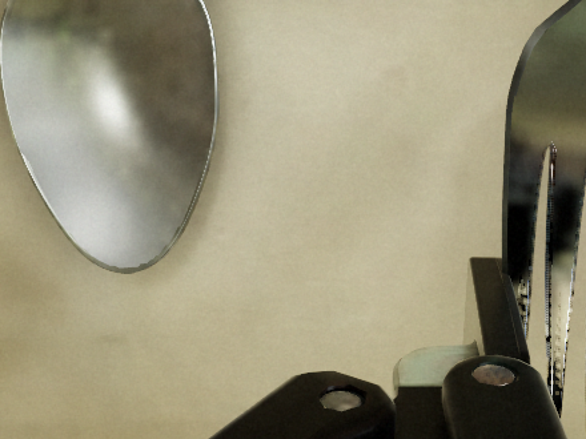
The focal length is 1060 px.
The lateral move that lines the hand up with the spoon at (119, 104) is 81 mm to the left.
The camera's distance to the spoon at (119, 104) comes out to 205 mm.
